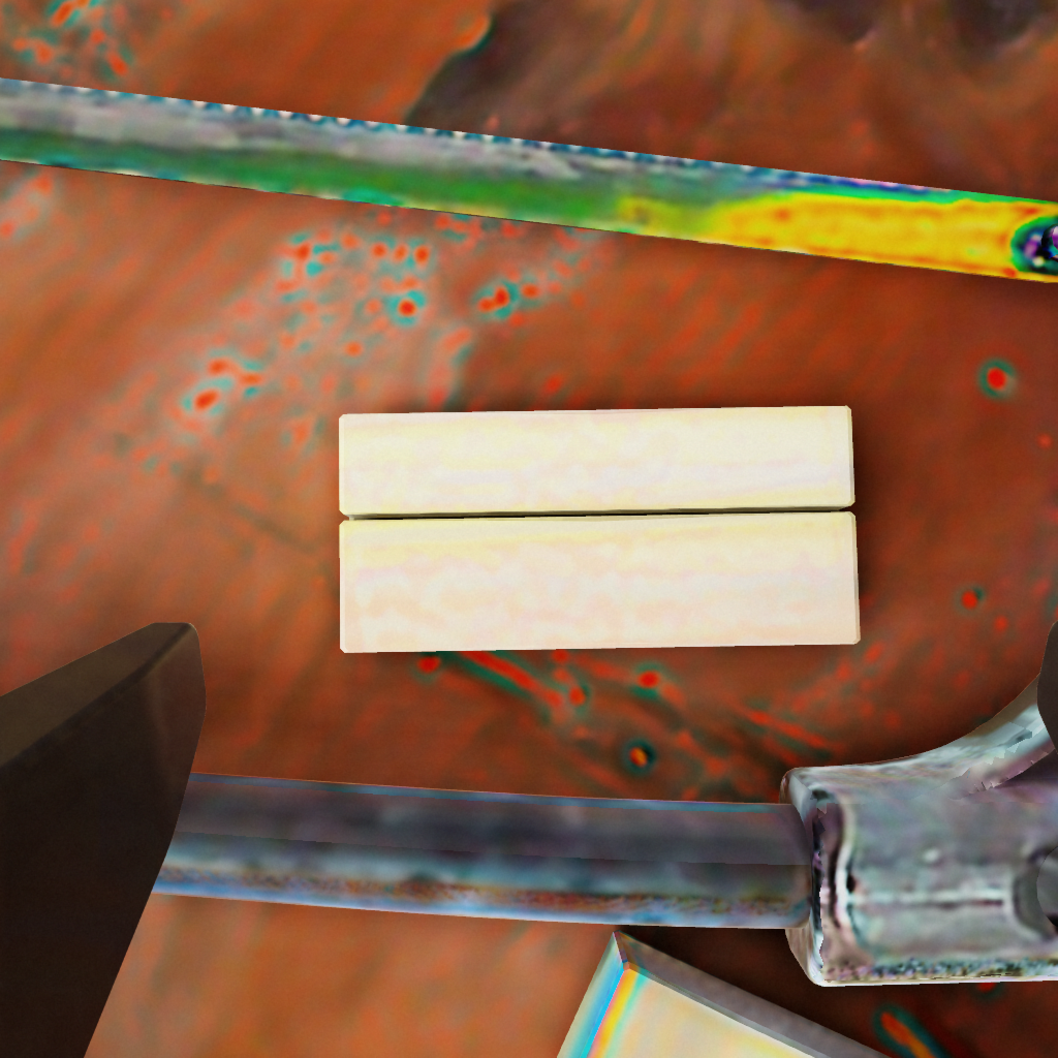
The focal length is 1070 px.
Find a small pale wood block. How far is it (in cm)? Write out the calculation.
Location: (475, 523)
Edges: (340, 533), (855, 524)
Size in pixels = √((855 - 340)² + (533 - 524)²) = 515 px
True size ≈ 7.3 cm
Depth = focal length · true size / size in pixels = 1070 · 7.3 / 515 = 15.2 cm
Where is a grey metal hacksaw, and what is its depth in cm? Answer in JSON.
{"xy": [880, 909], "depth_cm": 14.0}
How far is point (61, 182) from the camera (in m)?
0.174
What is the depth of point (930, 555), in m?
0.170
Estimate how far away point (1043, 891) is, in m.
0.140
